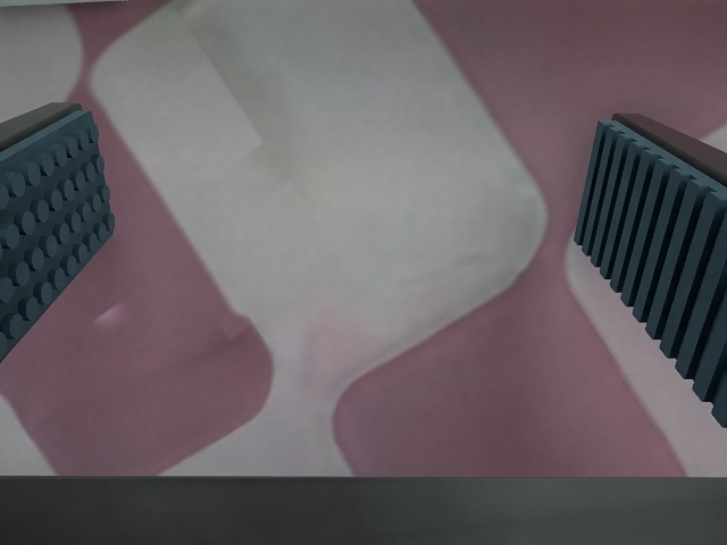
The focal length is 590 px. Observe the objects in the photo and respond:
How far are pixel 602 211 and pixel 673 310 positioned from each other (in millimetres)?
26

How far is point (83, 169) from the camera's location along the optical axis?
0.305 feet

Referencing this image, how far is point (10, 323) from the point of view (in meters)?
0.07

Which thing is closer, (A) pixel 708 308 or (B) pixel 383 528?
(B) pixel 383 528

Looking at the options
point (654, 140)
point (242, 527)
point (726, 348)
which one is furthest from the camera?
point (654, 140)

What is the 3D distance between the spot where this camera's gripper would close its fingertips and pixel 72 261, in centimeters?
5.2

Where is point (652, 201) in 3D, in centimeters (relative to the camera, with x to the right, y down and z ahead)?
(3.9, -1.0, 8.0)

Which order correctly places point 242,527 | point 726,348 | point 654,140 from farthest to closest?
point 654,140
point 726,348
point 242,527

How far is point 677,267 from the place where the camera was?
75 mm

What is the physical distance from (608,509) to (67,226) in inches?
3.27

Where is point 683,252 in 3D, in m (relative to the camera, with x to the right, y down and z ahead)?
(0.040, -0.002, 0.074)

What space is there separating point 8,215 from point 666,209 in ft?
0.27

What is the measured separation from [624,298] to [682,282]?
1.5 centimetres

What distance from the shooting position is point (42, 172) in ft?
0.26

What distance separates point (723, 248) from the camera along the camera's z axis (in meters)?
0.07

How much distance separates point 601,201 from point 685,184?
0.02m

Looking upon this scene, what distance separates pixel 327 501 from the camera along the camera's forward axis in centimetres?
2.6

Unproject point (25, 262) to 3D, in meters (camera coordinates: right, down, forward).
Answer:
(-0.043, -0.001, 0.076)

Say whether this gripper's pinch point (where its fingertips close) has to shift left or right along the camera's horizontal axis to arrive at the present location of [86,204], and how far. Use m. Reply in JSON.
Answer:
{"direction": "left", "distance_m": 0.041}

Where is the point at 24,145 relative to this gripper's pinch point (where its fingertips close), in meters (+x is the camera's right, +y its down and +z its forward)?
(-0.042, 0.006, -0.036)

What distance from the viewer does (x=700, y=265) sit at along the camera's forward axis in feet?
0.23

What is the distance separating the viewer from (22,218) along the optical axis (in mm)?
75

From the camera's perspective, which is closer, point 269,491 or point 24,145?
point 269,491

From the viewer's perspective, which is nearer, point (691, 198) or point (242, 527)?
point (242, 527)

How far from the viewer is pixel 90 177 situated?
3.71 inches
